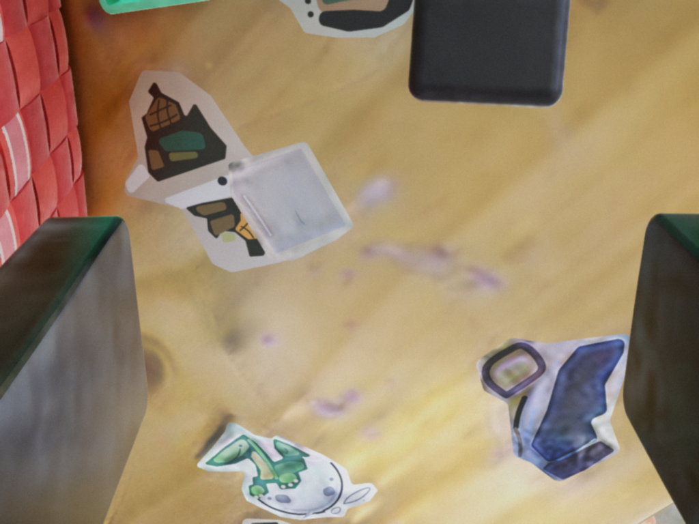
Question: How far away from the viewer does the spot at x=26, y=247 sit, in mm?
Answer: Somewhere near 66 mm.

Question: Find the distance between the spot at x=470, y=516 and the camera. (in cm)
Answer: It's 31.3 cm away.

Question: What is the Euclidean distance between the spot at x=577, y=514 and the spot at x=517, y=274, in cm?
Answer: Somewhere around 11.3 cm.

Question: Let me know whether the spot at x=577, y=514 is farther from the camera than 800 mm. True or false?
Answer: false

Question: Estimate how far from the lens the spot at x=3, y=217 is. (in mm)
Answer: About 179 mm.

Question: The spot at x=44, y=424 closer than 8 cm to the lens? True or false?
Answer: true

